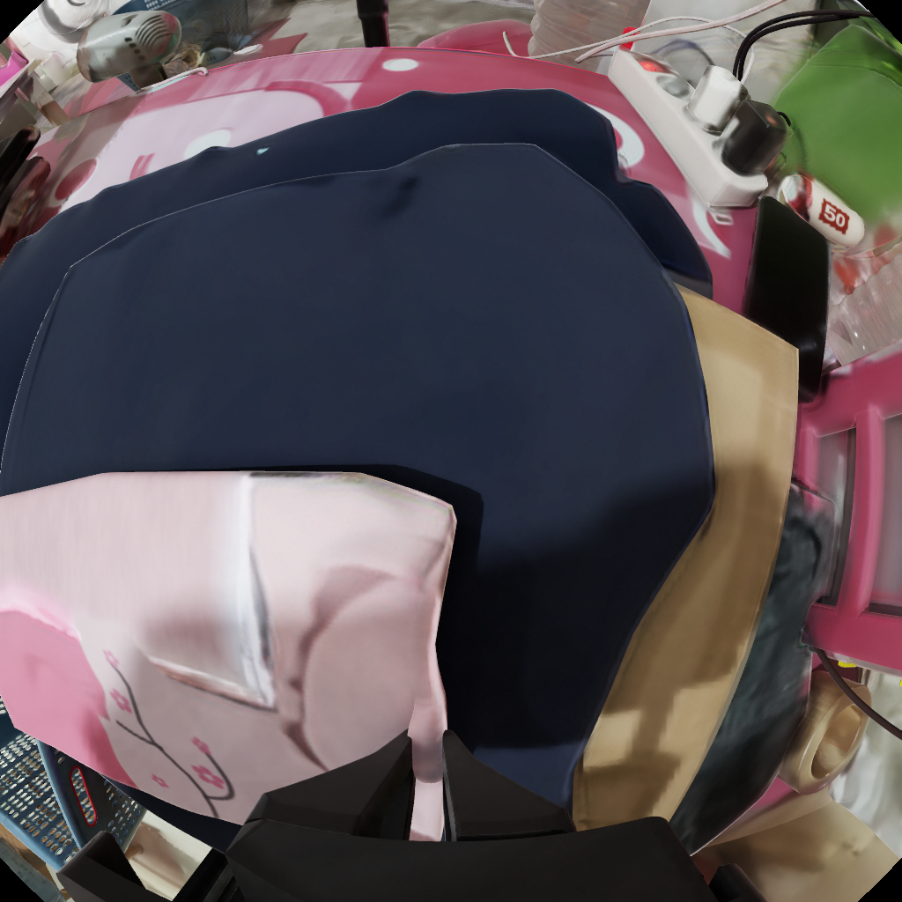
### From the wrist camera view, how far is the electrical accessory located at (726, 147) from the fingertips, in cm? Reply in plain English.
The distance separating the electrical accessory located at (726, 147) from the fingertips is 40.4 cm.

